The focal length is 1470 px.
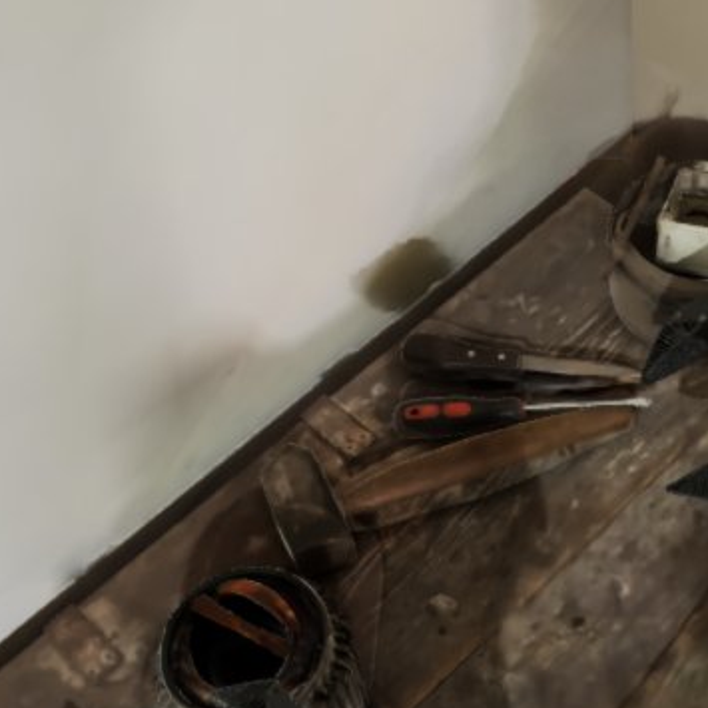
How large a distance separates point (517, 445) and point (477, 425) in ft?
0.14

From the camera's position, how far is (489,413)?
3.958ft

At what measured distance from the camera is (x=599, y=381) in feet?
4.04

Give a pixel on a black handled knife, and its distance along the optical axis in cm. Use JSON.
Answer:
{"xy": [431, 355], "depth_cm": 124.6}

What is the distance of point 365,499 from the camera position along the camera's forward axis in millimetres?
1175

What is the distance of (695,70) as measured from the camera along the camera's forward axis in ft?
4.50

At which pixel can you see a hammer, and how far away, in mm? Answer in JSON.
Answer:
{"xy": [503, 467], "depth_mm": 1174}

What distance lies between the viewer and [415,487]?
1.17 meters

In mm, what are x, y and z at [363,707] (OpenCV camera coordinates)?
(8, 258, 1077)

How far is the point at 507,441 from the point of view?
3.889 ft

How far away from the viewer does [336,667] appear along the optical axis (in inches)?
40.13

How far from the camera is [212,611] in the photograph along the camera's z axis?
1.03 metres

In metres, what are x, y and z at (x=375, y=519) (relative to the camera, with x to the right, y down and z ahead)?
(0.018, 0.132, 1.170)
